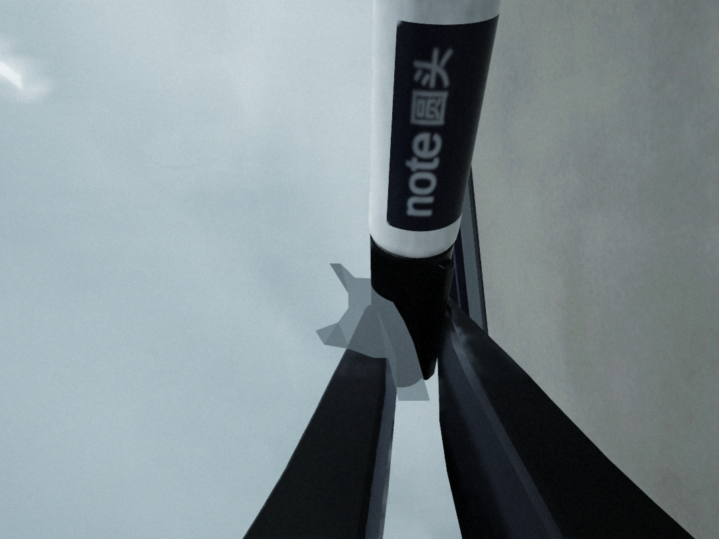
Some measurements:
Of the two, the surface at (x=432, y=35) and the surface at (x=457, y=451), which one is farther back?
The surface at (x=457, y=451)

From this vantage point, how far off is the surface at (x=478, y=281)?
About 240mm

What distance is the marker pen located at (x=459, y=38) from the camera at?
About 53mm

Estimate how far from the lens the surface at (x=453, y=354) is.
About 74mm

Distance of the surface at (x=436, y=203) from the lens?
About 67mm

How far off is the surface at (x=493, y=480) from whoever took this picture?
About 60mm

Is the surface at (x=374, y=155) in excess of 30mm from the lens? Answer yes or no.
Yes

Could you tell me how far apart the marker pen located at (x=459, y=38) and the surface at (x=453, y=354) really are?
About 45mm

